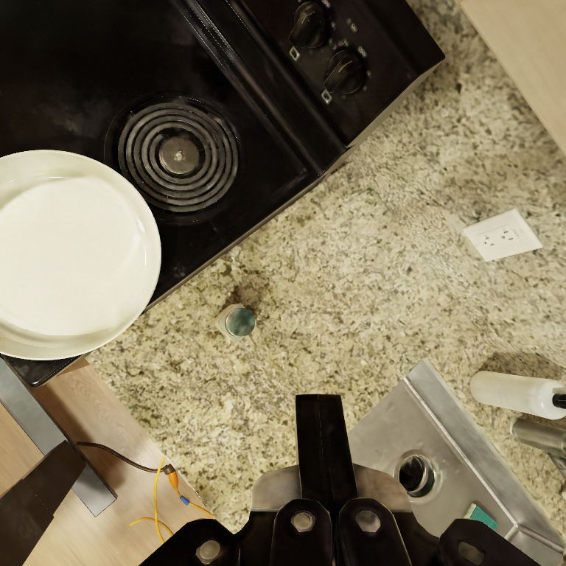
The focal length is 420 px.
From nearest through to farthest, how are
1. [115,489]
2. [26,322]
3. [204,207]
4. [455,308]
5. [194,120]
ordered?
[26,322], [204,207], [194,120], [455,308], [115,489]

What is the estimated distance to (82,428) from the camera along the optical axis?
4.656 ft

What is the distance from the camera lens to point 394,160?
74.2 cm

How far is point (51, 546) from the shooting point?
135.6 centimetres

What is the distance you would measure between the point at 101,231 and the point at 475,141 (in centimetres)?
55.5

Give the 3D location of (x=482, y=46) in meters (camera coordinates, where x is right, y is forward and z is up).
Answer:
(0.234, 0.497, 0.278)

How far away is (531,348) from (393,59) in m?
0.571

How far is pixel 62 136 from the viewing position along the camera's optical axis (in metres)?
0.656

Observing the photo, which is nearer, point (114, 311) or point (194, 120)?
point (114, 311)

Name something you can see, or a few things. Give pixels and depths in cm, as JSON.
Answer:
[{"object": "range knob", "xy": [306, 33], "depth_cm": 52.9}, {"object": "glass jar", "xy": [222, 329], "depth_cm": 65.3}, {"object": "soap bottle", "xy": [485, 390], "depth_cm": 79.9}]

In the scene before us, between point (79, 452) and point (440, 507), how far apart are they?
41.42 inches

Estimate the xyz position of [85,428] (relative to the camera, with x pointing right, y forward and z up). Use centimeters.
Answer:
(-66.5, 142.1, -48.9)

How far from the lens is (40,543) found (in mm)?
1350

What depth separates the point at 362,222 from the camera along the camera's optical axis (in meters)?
0.832

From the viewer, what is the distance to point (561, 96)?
0.636 ft

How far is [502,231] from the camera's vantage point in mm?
640

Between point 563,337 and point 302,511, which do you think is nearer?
point 302,511

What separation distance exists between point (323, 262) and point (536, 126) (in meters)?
0.401
